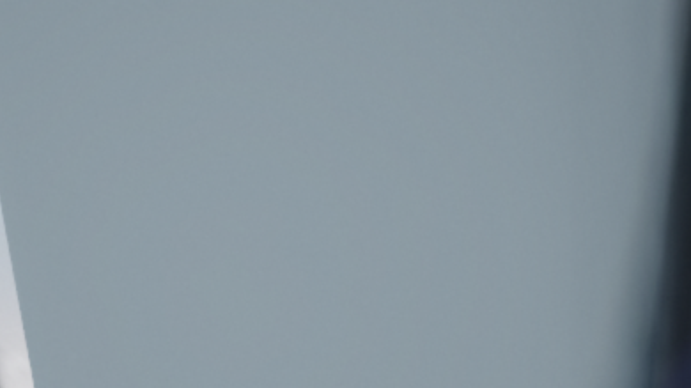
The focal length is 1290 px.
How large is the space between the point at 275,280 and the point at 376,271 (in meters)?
0.02

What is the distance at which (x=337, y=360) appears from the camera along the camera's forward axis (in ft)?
0.64

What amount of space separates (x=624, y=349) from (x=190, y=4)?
78mm

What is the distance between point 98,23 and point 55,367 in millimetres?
71

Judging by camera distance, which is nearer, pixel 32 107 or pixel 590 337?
pixel 590 337

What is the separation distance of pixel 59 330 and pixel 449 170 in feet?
0.30

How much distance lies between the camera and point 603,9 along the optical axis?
0.519 ft

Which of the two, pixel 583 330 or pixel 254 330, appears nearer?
pixel 583 330

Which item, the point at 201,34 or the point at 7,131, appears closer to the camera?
the point at 201,34

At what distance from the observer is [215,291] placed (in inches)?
8.08

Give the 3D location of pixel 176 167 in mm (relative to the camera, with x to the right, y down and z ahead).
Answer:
(-26, -4, 200)

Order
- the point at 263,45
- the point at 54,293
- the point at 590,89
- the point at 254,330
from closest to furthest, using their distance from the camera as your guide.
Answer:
the point at 590,89, the point at 263,45, the point at 254,330, the point at 54,293

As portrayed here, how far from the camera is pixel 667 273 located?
0.18 m

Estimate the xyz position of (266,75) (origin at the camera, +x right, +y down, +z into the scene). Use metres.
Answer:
(-0.011, -0.017, 0.183)

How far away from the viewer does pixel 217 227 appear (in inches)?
7.87

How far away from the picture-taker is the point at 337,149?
18.1 centimetres

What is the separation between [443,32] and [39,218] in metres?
0.09

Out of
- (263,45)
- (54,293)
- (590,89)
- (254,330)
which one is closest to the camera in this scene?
(590,89)

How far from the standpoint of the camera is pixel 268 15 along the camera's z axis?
179 millimetres

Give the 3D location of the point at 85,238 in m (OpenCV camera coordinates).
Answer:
(-0.044, 0.008, 0.218)

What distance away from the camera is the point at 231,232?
0.20 metres

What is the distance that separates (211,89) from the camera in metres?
0.19

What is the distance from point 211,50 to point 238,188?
2.1 centimetres
